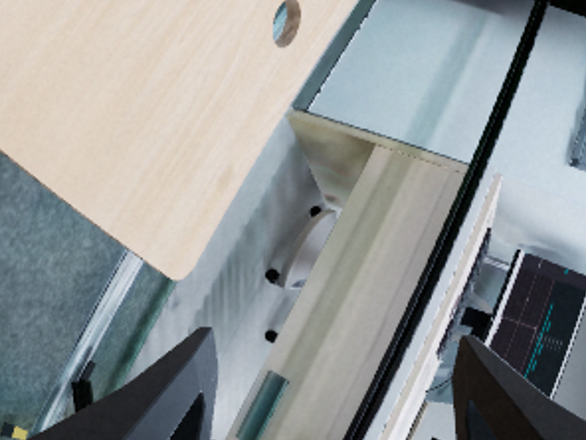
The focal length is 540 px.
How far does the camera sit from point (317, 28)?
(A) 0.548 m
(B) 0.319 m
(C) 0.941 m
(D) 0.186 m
(A)

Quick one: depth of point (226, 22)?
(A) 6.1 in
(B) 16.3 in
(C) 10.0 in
(B)

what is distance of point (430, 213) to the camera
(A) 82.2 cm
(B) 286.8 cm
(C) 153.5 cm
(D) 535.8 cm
(C)

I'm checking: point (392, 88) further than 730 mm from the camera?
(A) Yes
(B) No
(A)

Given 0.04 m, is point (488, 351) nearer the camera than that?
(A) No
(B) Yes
(A)

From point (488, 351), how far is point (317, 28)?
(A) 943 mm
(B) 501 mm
(B)

